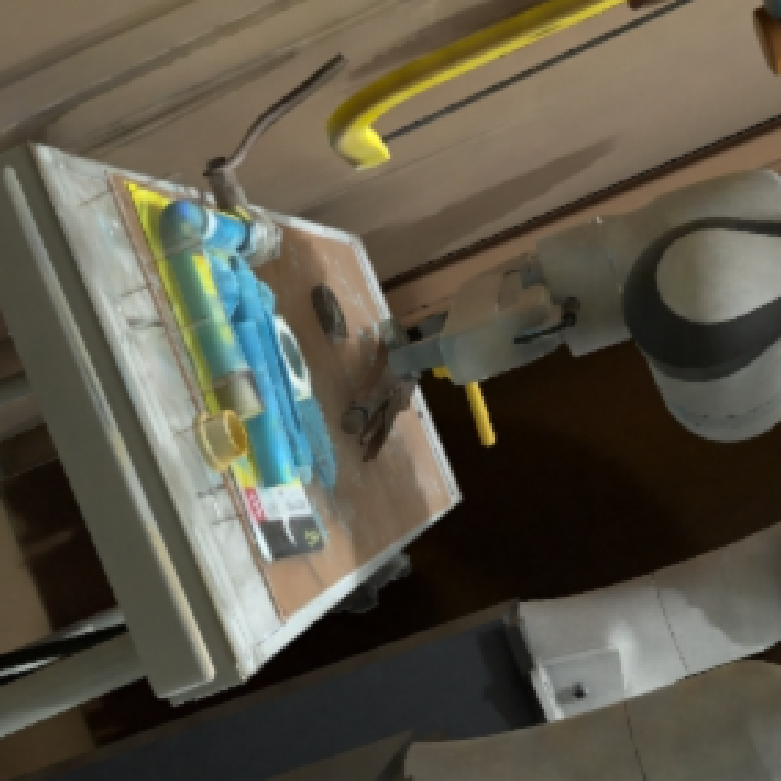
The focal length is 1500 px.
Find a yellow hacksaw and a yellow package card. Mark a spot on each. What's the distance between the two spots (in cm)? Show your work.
Yellow hacksaw: at (347, 116), depth ≈ 82.2 cm
Yellow package card: at (174, 303), depth ≈ 78.6 cm
Difference across the image ≈ 14.0 cm
Depth difference = 82.2 - 78.6 = 3.6 cm
Straight-line distance = sqrt(difference across the image^2 + depth difference^2) = sqrt(14.0^2 + 3.6^2) = 14.5 cm
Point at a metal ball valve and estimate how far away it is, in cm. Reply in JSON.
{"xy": [259, 226], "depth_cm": 96.6}
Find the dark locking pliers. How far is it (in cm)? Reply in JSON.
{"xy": [369, 400], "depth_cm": 116.4}
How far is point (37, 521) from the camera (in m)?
2.235
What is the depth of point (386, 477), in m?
1.218
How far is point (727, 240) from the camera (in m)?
0.901
